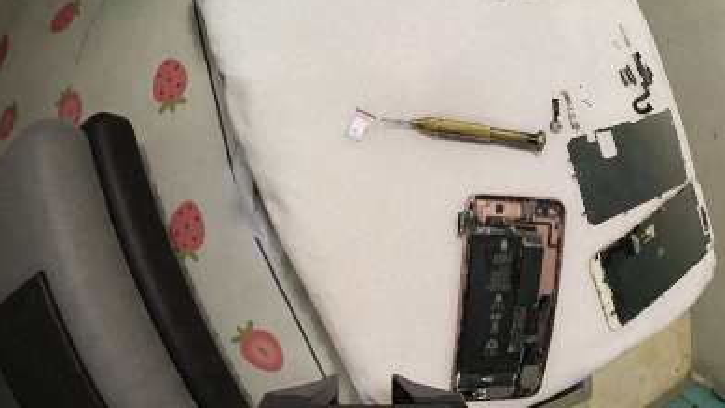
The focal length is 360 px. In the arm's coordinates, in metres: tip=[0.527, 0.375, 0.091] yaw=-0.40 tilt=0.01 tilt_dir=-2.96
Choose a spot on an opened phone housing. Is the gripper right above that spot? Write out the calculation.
Opened phone housing: pixel (481, 362)
Going straight down, the gripper lands at: (367, 340)
Gap right in the picture ≈ 0.087 m
Gap up in the picture ≈ -0.018 m
Picture right, in the arm's axes = (cos(yaw), sin(yaw)) = (cos(-0.40), sin(-0.40)) = (0.921, -0.389)
Picture up, in the arm's axes = (-sin(yaw), cos(yaw)) = (0.389, 0.921)
Move = gap right * picture right + gap up * picture up = 0.087 * (0.921, -0.389) + (-0.018) * (0.389, 0.921) = (0.073, -0.050) m
New position = tip + move = (0.527, 0.375) + (0.073, -0.050) = (0.600, 0.325) m
Length of the move = sqrt(0.073^2 + (-0.050)^2) = 0.088 m
Lined up (within 0.02 m)? 0.088 >= 0.02, so no
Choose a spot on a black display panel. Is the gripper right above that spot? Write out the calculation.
Black display panel: pixel (673, 252)
Going straight down, the gripper lands at: (367, 340)
Gap right in the picture ≈ 0.273 m
Gap up in the picture ≈ 0.068 m
Picture right, in the arm's axes = (cos(yaw), sin(yaw)) = (cos(-0.40), sin(-0.40)) = (0.921, -0.389)
Picture up, in the arm's axes = (-sin(yaw), cos(yaw)) = (0.389, 0.921)
Move = gap right * picture right + gap up * picture up = 0.273 * (0.921, -0.389) + 0.068 * (0.389, 0.921) = (0.278, -0.044) m
New position = tip + move = (0.527, 0.375) + (0.278, -0.044) = (0.805, 0.331) m
Length of the move = sqrt(0.278^2 + (-0.044)^2) = 0.281 m
Lined up (within 0.02 m)? 0.281 >= 0.02, so no
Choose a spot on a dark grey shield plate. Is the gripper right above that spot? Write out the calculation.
Dark grey shield plate: pixel (645, 149)
Going straight down, the gripper lands at: (367, 340)
Gap right in the picture ≈ 0.231 m
Gap up in the picture ≈ 0.154 m
Picture right, in the arm's axes = (cos(yaw), sin(yaw)) = (cos(-0.40), sin(-0.40)) = (0.921, -0.389)
Picture up, in the arm's axes = (-sin(yaw), cos(yaw)) = (0.389, 0.921)
Move = gap right * picture right + gap up * picture up = 0.231 * (0.921, -0.389) + 0.154 * (0.389, 0.921) = (0.273, 0.052) m
New position = tip + move = (0.527, 0.375) + (0.273, 0.052) = (0.800, 0.427) m
Length of the move = sqrt(0.273^2 + 0.052^2) = 0.278 m
Lined up (within 0.02 m)? 0.278 >= 0.02, so no
